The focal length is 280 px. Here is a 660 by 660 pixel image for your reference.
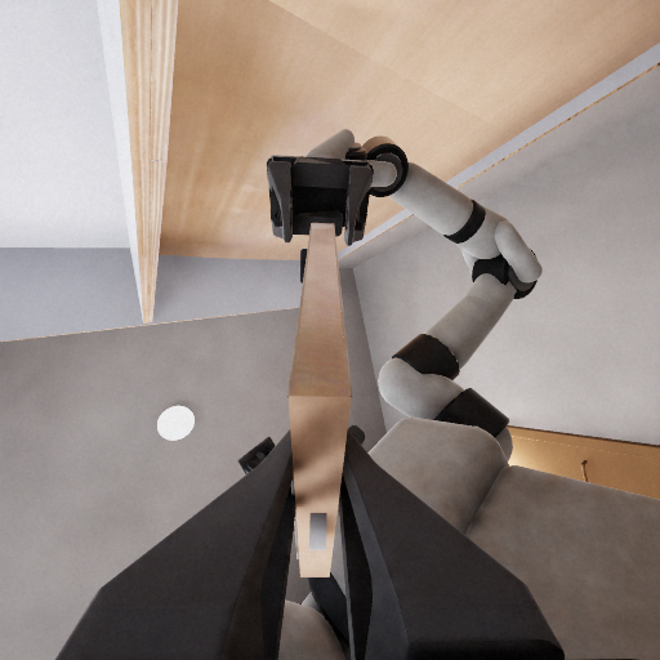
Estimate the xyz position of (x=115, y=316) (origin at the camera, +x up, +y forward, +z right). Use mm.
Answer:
(66, 1380, -1040)

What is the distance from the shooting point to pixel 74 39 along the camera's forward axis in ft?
1.793

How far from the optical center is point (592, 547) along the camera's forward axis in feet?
0.588

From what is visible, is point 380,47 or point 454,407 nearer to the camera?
point 454,407

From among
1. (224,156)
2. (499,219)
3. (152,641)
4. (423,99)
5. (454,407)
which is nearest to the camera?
(152,641)

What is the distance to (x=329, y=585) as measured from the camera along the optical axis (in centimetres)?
22.3

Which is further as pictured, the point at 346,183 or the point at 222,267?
the point at 222,267

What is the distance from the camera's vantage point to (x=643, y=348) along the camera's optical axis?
1.323 metres

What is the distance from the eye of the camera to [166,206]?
3.595 feet

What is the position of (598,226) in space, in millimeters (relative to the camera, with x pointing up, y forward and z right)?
(506, 1389, 1311)

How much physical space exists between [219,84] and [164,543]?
34.53 inches

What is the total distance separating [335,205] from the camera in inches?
11.88

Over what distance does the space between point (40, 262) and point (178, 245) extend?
56.1 centimetres

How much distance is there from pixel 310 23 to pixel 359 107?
24.5cm

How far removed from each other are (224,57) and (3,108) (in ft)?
1.737

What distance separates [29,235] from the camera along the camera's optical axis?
1.157 meters

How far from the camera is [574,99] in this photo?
2.904 feet

